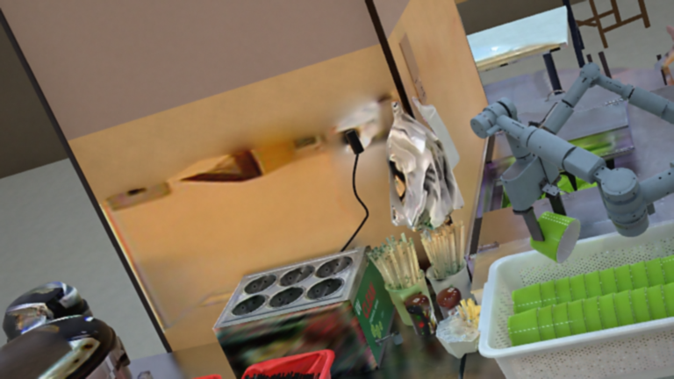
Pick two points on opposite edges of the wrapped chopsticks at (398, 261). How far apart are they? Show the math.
True size ≈ 10.7 cm
Opposite edges: (381, 273), (415, 251)
Size in pixels = √((415 - 381)² + (273 - 251)²) = 40 px
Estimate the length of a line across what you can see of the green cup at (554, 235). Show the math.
True size ≈ 10.0 cm
Opposite edges: (546, 256), (563, 215)
Size in pixels = √((563 - 546)² + (256 - 215)²) = 44 px
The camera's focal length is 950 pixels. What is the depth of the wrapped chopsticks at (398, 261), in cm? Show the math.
Distance = focal length × true size / size in pixels = 950 × 10.7 / 40 = 254.1 cm
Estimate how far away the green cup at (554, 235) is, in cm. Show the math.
Distance = focal length × true size / size in pixels = 950 × 10.0 / 44 = 215.9 cm
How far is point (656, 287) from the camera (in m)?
2.08
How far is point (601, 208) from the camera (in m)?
2.54
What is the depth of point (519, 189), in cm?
206.8
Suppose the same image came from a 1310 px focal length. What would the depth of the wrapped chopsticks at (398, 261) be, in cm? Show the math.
Distance = focal length × true size / size in pixels = 1310 × 10.7 / 40 = 350.4 cm
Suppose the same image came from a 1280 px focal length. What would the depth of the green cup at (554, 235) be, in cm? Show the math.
Distance = focal length × true size / size in pixels = 1280 × 10.0 / 44 = 290.9 cm
